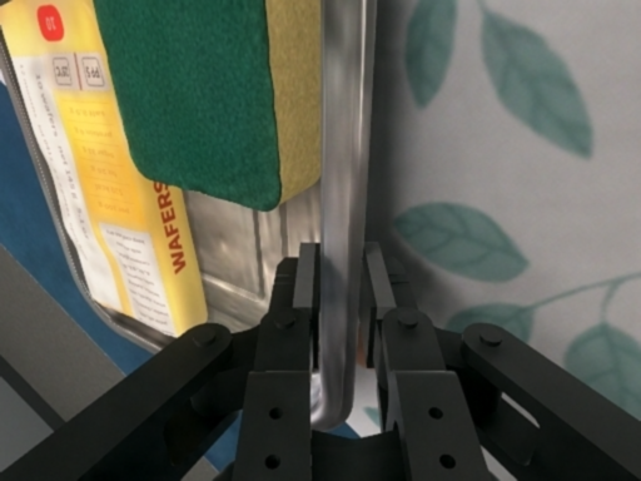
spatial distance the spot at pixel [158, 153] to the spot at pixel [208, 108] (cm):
3
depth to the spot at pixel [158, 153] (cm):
14
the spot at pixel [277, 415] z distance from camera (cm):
8
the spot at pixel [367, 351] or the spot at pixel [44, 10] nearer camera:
spot at pixel [367, 351]
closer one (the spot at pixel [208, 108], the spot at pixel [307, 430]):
spot at pixel [307, 430]
